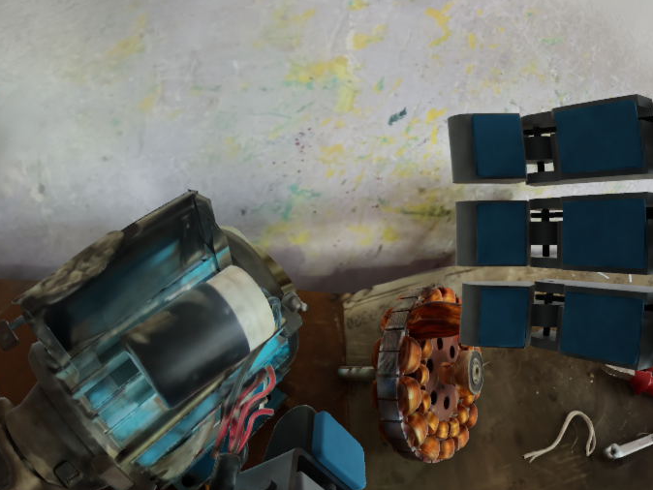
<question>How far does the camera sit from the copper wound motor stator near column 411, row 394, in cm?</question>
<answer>It's 20.5 cm away.</answer>
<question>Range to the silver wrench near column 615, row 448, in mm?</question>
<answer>About 251 mm from the camera.</answer>
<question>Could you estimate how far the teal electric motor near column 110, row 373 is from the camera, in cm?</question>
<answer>Close to 16.6 cm.</answer>
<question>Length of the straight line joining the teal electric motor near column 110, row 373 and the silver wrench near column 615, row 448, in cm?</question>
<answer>It's about 41.3 cm.</answer>
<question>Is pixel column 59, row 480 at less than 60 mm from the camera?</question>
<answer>no</answer>
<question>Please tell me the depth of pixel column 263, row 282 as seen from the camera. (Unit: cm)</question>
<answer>Pixel column 263, row 282 sits about 22.2 cm away.</answer>
